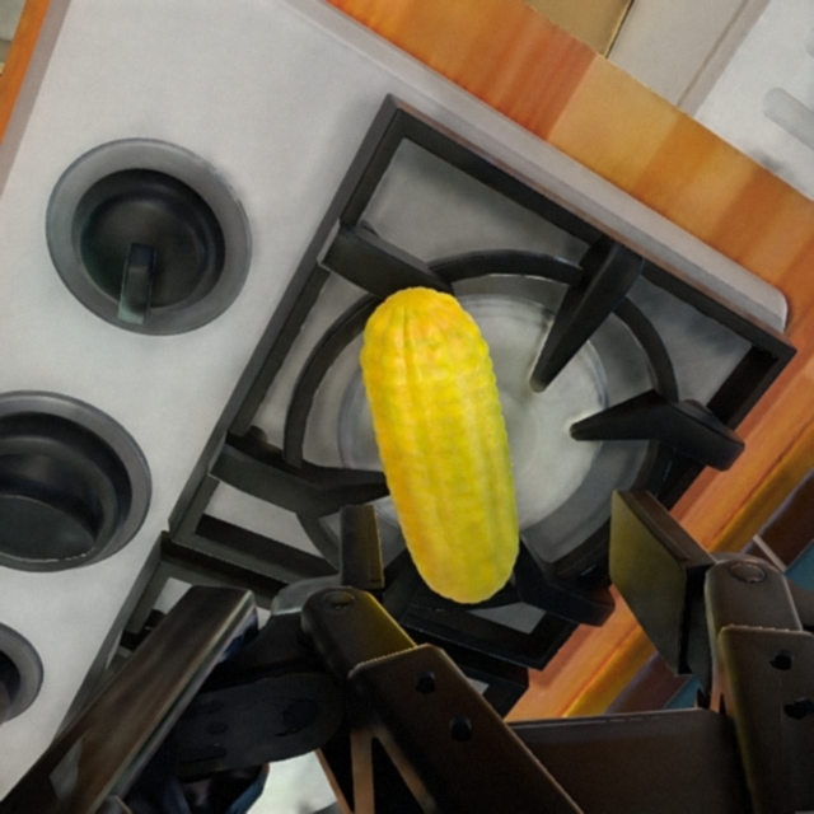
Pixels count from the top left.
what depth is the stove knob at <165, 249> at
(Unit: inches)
About 7.1 in.
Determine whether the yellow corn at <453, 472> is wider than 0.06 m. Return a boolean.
False
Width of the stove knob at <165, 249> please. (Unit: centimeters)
About 3.4 cm.
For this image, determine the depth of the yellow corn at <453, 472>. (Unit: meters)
About 0.178 m.
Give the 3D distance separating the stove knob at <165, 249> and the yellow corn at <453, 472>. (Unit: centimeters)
About 8.5 cm.
